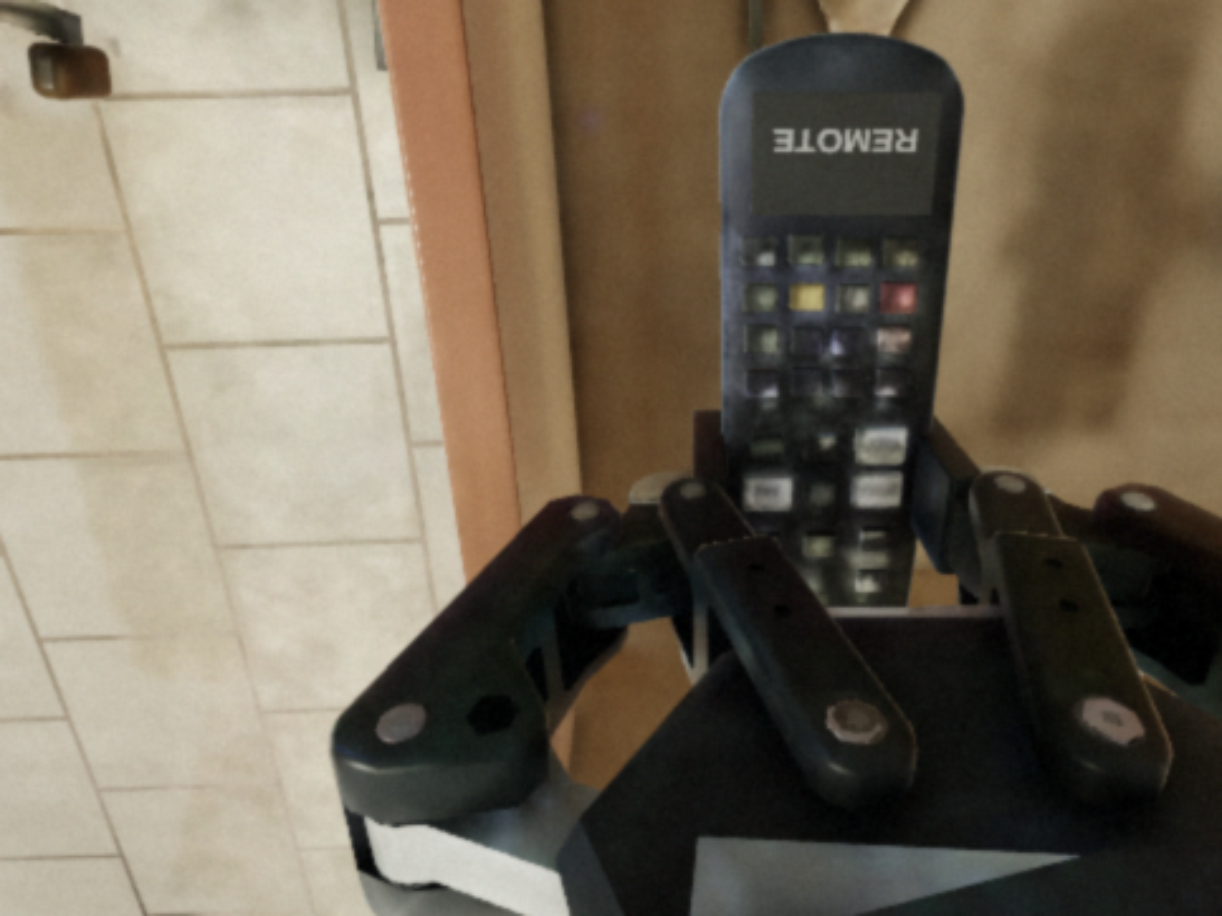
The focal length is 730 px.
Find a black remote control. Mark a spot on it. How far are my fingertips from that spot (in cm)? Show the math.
Where the fingertips would meet: at (805, 442), depth ≈ 17.3 cm
Black remote control: at (841, 112), depth ≈ 13.0 cm
Ahead = object depth − fingertip depth = 13.0 − 17.3 = -4.3 cm
Right of the fingertips ≈ -0.1 cm
Down from the fingertips ≈ -6.1 cm
Straight-line distance = √(ahead² + right² + down²) = √((-4.3)² + (-0.1)² + (-6.1)²) = 7.5 cm
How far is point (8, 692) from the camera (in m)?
1.175
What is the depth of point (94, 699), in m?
1.183
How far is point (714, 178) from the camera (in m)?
0.318
